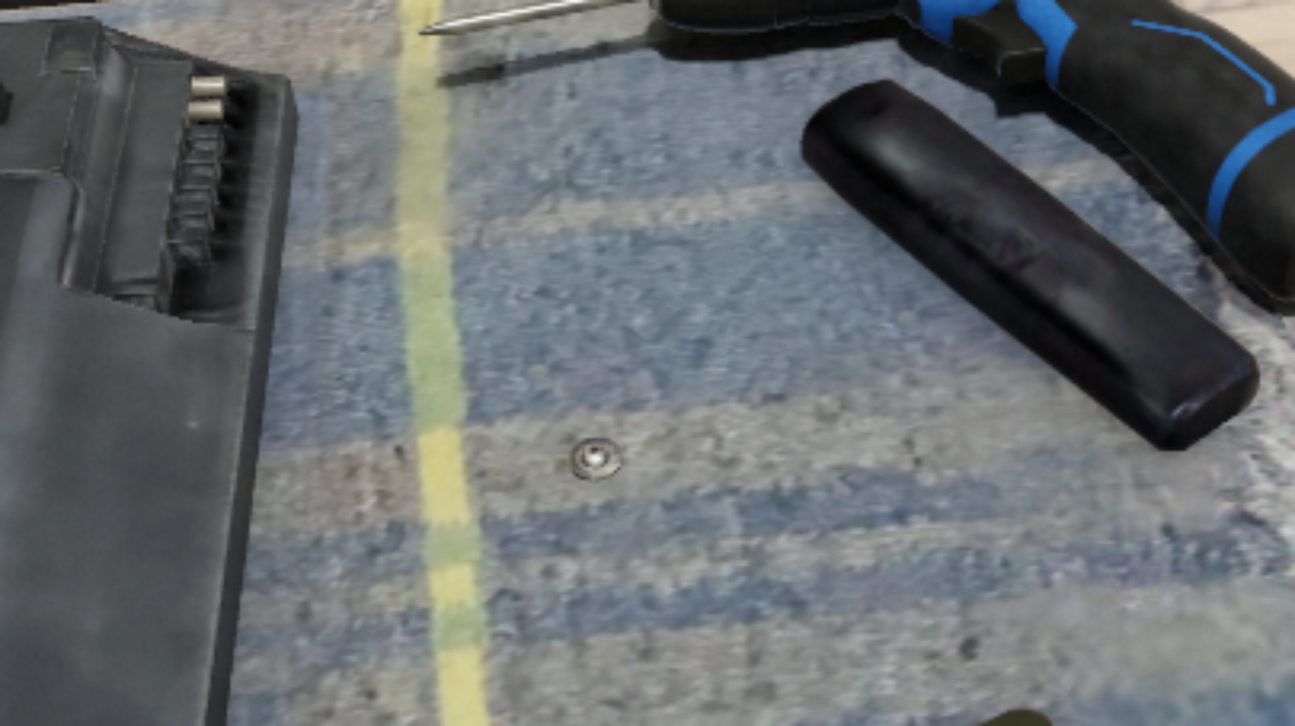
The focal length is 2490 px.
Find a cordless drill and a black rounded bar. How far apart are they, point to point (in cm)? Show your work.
Cordless drill: pixel (1277, 158), depth: about 74.7 cm
Black rounded bar: pixel (983, 251), depth: about 76.6 cm
Difference across the image: about 9.0 cm
Depth difference = 76.6 - 74.7 = 1.9 cm
Distance = sqrt(difference across the image^2 + depth difference^2) = sqrt(9.0^2 + 1.9^2) = 9.2 cm
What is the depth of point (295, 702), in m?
0.689
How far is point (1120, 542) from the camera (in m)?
0.711
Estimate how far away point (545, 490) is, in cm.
73.5
